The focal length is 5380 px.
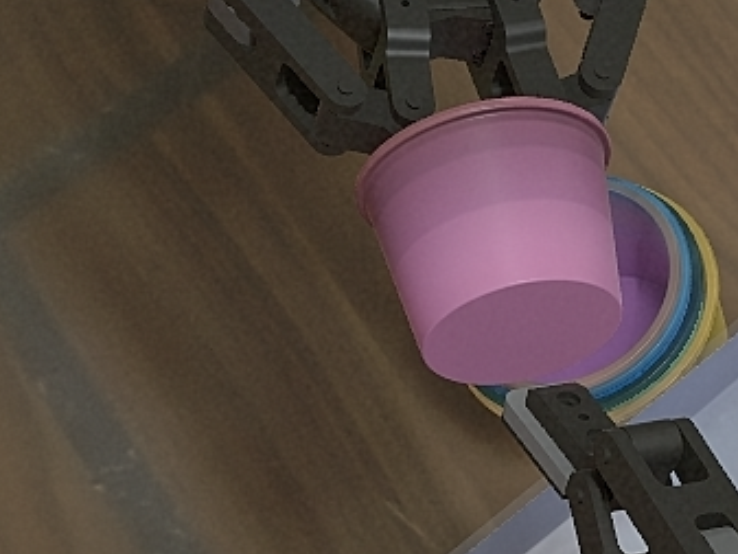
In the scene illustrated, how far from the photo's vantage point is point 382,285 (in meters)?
1.77

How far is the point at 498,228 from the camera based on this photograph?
1434 mm

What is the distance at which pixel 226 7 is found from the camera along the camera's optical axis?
1.49 m

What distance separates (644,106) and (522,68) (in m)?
0.28

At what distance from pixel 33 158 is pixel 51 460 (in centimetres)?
11.8

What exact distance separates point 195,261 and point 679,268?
204 mm

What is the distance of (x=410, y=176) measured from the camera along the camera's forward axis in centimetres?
144.9

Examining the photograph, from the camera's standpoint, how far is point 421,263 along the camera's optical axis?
4.735ft

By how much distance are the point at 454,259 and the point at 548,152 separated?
40mm

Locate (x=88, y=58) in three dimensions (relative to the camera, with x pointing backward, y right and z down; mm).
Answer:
(-1850, -96, -75)

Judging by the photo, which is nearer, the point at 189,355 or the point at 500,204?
the point at 500,204

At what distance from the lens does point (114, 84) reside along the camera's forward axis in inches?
72.49

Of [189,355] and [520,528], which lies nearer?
[520,528]

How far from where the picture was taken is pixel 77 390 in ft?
5.86

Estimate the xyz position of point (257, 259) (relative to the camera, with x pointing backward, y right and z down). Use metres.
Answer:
(-1.788, -0.037, -0.006)

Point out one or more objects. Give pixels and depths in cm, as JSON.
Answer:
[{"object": "blue cup", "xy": [651, 360], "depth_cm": 165.4}]

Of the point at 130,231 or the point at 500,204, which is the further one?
the point at 130,231

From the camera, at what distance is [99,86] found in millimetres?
1843
